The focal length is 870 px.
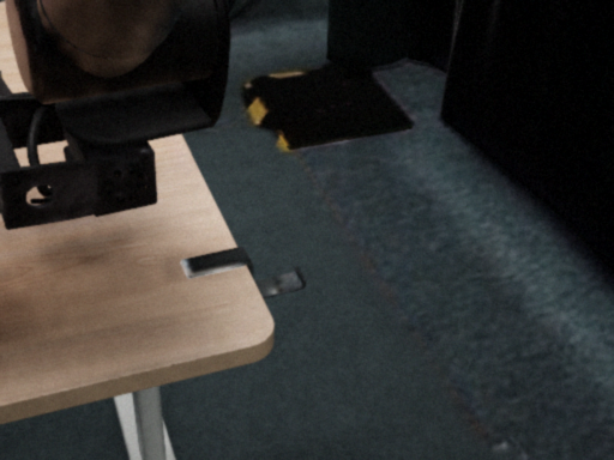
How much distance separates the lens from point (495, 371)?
55.09 inches

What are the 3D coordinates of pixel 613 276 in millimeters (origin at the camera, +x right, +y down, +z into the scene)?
(567, 85, 1605)

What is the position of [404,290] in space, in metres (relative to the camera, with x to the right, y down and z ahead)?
(0.175, 0.108, 1.551)

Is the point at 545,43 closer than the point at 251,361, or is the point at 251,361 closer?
the point at 251,361

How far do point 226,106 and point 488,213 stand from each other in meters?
0.691

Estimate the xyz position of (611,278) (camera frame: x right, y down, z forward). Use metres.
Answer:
(0.560, 0.089, 1.599)

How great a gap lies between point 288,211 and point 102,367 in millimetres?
1210

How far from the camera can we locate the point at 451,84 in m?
1.942

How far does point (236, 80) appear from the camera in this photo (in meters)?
2.164

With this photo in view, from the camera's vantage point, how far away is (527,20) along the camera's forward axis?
5.433ft

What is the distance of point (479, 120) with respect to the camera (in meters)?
1.878

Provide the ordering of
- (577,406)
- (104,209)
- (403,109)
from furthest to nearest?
(403,109) > (577,406) > (104,209)

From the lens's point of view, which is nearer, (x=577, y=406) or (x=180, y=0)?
(x=180, y=0)

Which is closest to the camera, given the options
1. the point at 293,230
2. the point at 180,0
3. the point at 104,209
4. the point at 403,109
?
the point at 180,0

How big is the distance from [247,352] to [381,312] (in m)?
0.969

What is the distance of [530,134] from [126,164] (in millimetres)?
1326

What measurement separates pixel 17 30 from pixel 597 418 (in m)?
1.107

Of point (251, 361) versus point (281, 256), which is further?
point (281, 256)

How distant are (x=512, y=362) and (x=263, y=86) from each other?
39.78 inches

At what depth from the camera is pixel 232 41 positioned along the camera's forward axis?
2344 millimetres

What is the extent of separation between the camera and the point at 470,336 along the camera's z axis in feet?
4.802

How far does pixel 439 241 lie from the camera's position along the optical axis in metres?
1.670

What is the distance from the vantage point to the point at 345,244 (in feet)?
5.413
